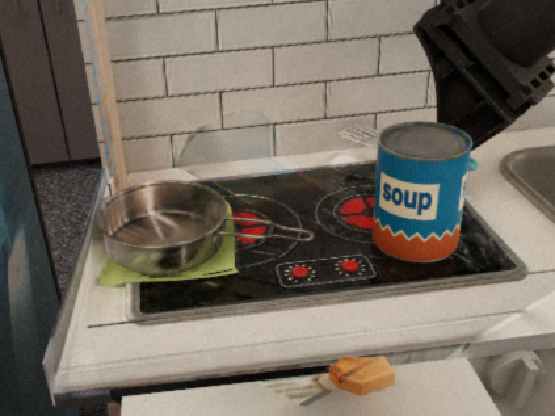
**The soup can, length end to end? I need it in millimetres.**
104 mm

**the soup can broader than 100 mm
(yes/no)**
no

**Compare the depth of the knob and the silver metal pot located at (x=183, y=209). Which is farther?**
the silver metal pot

